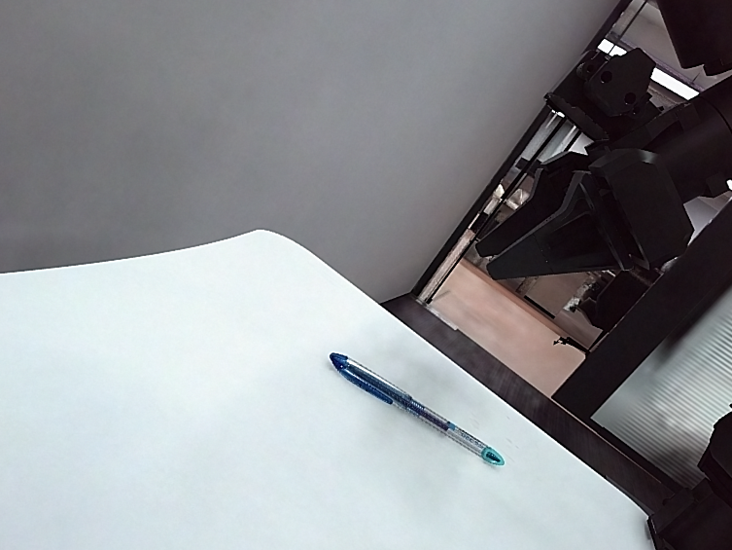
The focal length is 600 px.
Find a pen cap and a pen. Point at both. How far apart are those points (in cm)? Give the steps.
Pen cap: pixel (360, 374), depth ≈ 40.8 cm
Pen: pixel (432, 417), depth ≈ 41.8 cm
Difference across the image ≈ 5.9 cm
Depth difference = 41.8 - 40.8 = 1.0 cm
Total distance = √(difference across the image² + depth difference²) = √(5.9² + 1.0²) = 6.0 cm
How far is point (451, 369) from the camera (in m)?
0.564
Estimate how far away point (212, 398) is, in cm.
29.9
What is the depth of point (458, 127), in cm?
212.8
